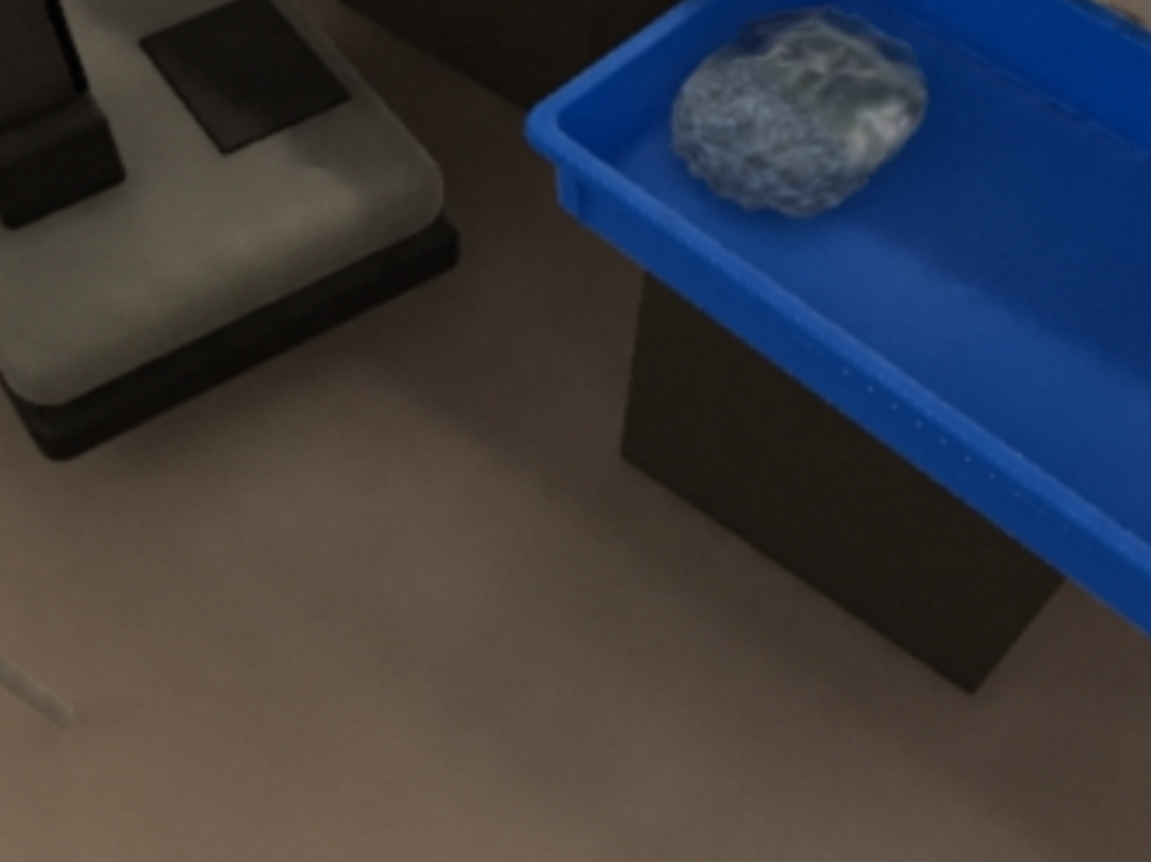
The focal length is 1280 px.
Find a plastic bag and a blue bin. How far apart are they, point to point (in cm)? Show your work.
Plastic bag: at (786, 113), depth ≈ 90.0 cm
Blue bin: at (1142, 280), depth ≈ 89.2 cm
Difference in the image plane ≈ 27.3 cm
Depth difference = 90.0 − 89.2 = 0.8 cm
Straight-line distance = √(difference in the image plane² + depth difference²) = √(27.3² + 0.8²) = 27.3 cm
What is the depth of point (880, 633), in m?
1.236
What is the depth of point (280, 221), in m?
1.237
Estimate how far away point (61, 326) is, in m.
1.175
